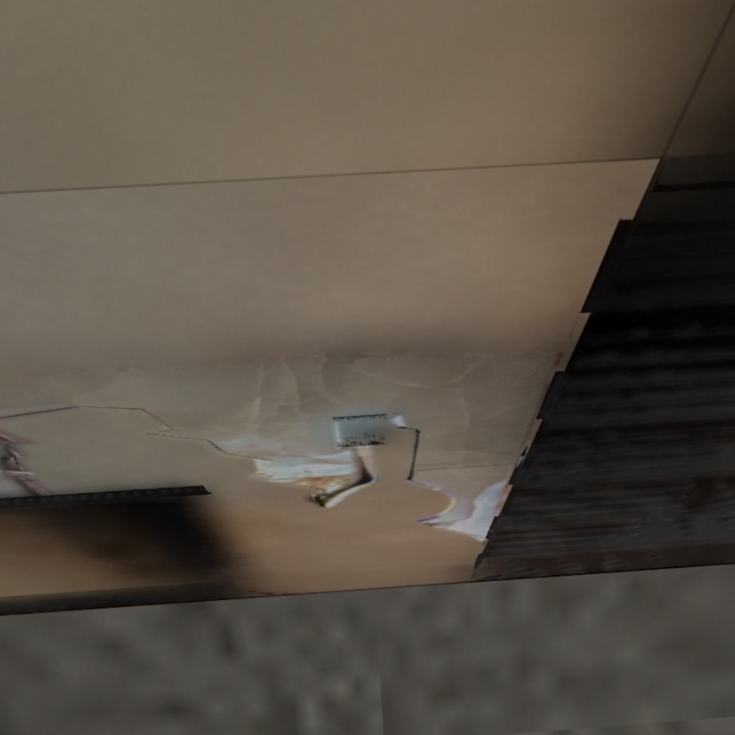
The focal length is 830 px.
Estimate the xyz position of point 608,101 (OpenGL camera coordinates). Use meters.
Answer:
(0.172, 0.190, -0.586)

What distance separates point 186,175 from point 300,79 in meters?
0.134

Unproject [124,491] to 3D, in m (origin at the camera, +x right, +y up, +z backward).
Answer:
(-0.379, -0.194, -1.310)

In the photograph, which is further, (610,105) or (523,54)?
(610,105)

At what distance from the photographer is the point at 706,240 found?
76.0 cm

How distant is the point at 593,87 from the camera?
573 millimetres

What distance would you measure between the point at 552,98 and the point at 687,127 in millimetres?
116

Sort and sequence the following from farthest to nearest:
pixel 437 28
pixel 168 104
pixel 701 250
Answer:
pixel 701 250 > pixel 168 104 > pixel 437 28

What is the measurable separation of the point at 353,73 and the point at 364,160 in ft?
0.298

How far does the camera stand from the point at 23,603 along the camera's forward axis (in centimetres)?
203.5

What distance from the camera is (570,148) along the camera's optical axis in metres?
0.632

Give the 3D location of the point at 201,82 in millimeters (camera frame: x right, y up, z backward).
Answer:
(-109, 189, -550)

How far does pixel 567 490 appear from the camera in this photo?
1464mm

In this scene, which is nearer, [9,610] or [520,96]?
[520,96]

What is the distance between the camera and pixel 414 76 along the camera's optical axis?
1.819ft

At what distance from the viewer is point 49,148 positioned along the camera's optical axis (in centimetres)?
60.1

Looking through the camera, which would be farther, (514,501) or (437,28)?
(514,501)

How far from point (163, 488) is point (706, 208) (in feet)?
3.008

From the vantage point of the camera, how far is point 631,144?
2.073ft

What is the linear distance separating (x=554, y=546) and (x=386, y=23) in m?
1.526

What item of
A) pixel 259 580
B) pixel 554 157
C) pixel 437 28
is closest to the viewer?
pixel 437 28

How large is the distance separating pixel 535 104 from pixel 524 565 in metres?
1.609

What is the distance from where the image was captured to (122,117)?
576mm
